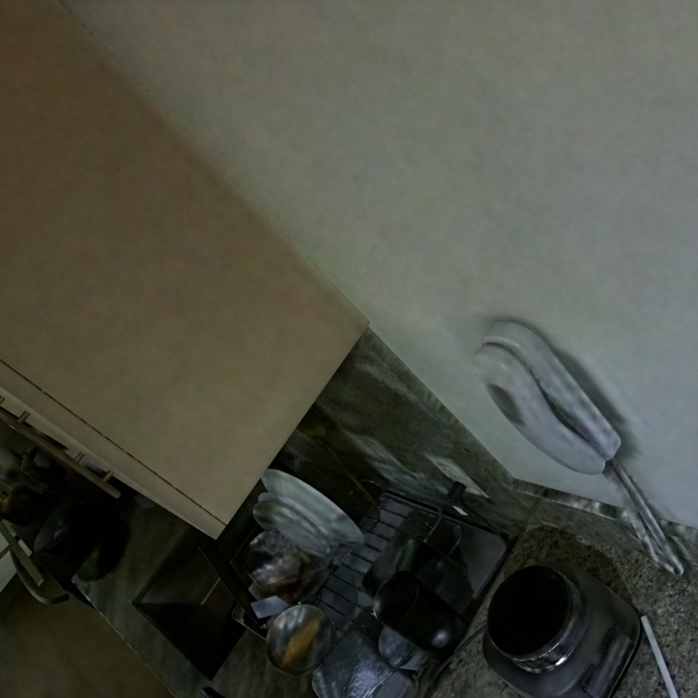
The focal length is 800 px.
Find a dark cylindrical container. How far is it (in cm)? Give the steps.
Pixel: (441, 637)
Opposite edges: (403, 638), (435, 592)
Size in pixels = √((435 - 403)² + (638 - 592)²) = 56 px
Physical size ≈ 8.2 cm
Distance from the camera = focal length · physical size / size in pixels = 800 · 8.2 / 56 = 117.1 cm
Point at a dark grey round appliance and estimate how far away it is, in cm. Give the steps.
Pixel: (553, 632)
Opposite edges: (490, 602), (626, 671)
Size in pixels = √((626 - 490)² + (671 - 602)²) = 153 px
Physical size ≈ 18.7 cm
Distance from the camera = focal length · physical size / size in pixels = 800 · 18.7 / 153 = 97.8 cm
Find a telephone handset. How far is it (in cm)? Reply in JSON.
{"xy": [493, 375], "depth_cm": 77.7}
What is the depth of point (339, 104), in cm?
65.1
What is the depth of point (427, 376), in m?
1.062
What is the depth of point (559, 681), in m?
0.972
